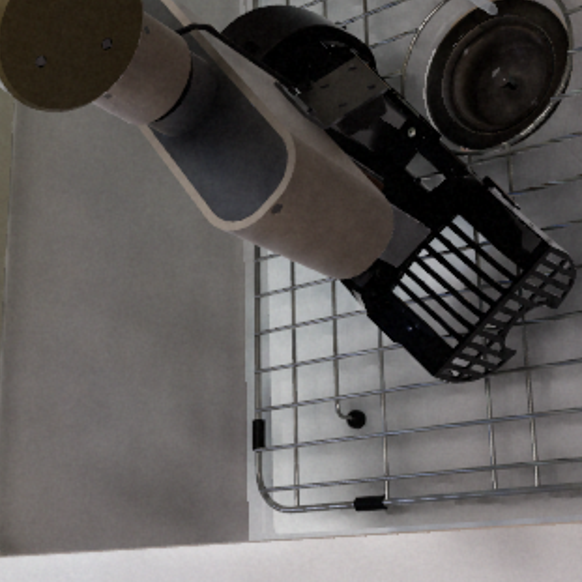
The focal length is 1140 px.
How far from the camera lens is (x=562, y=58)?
73.7 centimetres

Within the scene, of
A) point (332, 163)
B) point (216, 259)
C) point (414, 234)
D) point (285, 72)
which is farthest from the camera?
point (216, 259)

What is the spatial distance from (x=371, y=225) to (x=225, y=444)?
35.3 cm

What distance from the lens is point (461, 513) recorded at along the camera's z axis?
2.334 feet

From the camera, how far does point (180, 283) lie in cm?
79.6

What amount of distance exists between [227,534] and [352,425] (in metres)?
0.116

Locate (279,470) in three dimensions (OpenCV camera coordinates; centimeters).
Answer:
(-0.8, 12.5, 80.4)

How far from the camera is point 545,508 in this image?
679mm

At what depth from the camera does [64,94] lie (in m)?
0.331

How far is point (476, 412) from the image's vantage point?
28.34 inches

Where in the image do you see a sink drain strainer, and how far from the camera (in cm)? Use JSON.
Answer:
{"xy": [509, 72], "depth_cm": 79.3}

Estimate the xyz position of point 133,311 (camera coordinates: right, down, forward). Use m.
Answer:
(-0.104, 0.014, 0.754)

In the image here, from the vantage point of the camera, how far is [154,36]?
436 millimetres

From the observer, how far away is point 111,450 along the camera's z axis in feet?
2.349

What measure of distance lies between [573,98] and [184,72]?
0.354 m

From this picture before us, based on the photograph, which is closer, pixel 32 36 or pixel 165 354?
pixel 32 36

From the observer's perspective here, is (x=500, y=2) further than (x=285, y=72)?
Yes

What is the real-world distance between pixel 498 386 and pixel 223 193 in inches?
12.53
